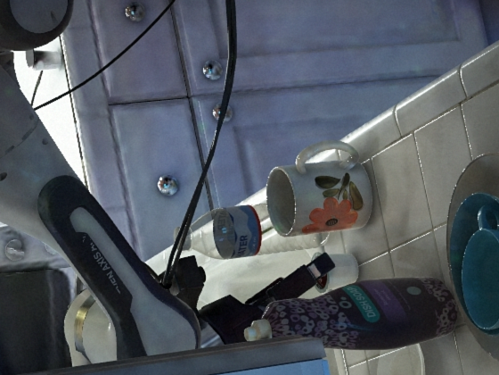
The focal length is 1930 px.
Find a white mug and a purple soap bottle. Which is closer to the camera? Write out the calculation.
White mug: at (294, 204), depth ≈ 230.1 cm
Purple soap bottle: at (424, 308), depth ≈ 208.5 cm
Compare the depths: 208.5 < 230.1
Answer: purple soap bottle
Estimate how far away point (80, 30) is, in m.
3.199
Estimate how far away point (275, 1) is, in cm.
338.0
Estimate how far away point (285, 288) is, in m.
2.206
